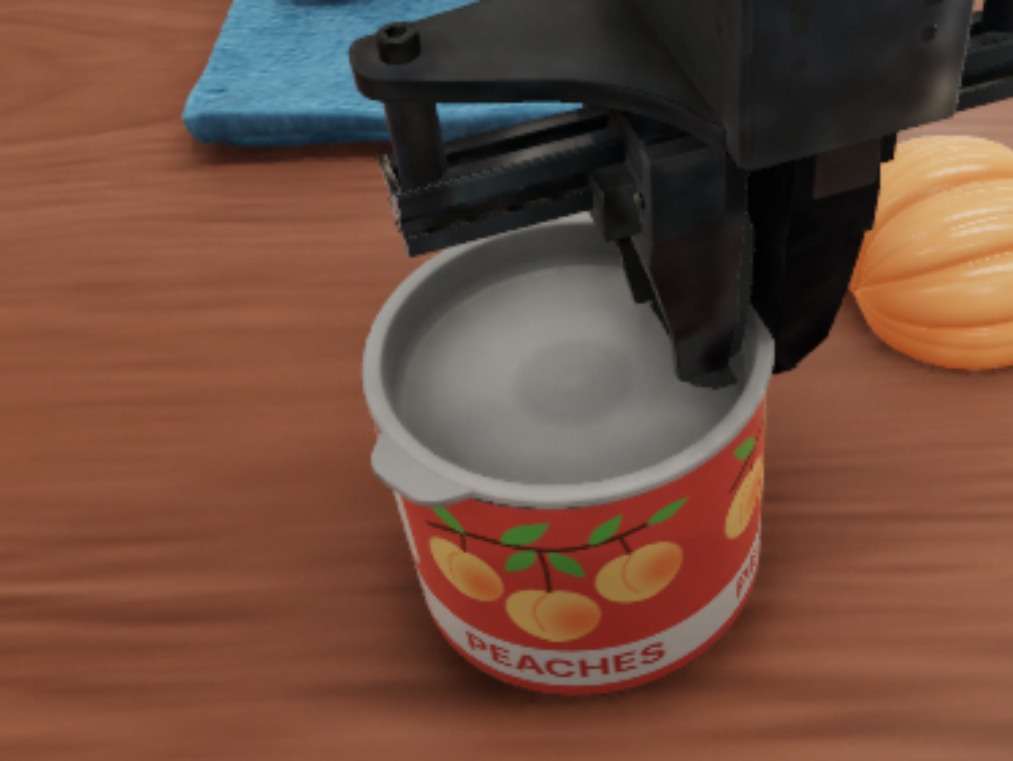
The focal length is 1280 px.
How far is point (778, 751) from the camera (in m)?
0.217
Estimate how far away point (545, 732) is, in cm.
22.0
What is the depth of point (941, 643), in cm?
23.1
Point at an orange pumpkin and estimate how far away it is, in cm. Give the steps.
Location: (987, 269)
Endpoints: (943, 365), (1001, 143)
Span in pixels = sqrt((1001 - 943)**2 + (365 - 143)**2) = 229 px
Physical span ~ 5.2 cm
Distance = focal length * physical span / span in pixels = 1280 * 5.2 / 229 = 29.1 cm
